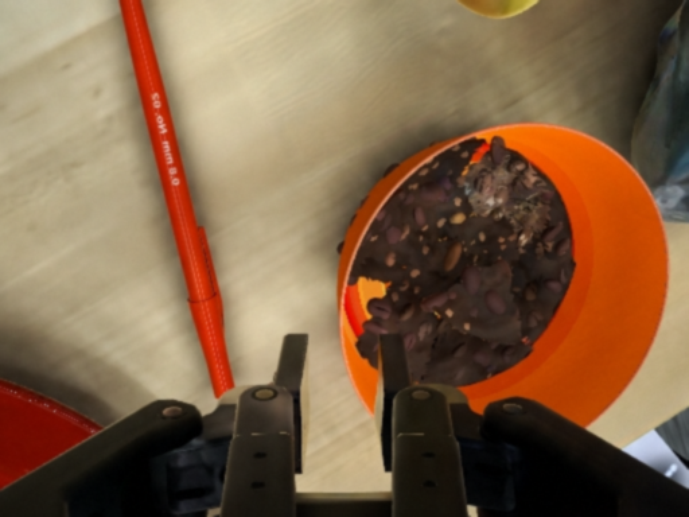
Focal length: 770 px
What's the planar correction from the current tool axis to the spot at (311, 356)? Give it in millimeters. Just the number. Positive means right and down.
-12, 31
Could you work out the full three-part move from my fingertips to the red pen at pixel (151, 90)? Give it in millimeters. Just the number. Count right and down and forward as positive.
-61, -70, 58
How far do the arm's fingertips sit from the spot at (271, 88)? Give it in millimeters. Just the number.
106
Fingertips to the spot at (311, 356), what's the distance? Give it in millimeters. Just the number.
87
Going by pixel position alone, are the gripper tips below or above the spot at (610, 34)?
below
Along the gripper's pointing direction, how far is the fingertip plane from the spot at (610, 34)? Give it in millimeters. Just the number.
112
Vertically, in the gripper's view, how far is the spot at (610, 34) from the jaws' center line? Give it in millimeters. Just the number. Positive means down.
-87
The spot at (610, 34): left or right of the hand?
right
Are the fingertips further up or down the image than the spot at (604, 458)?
up
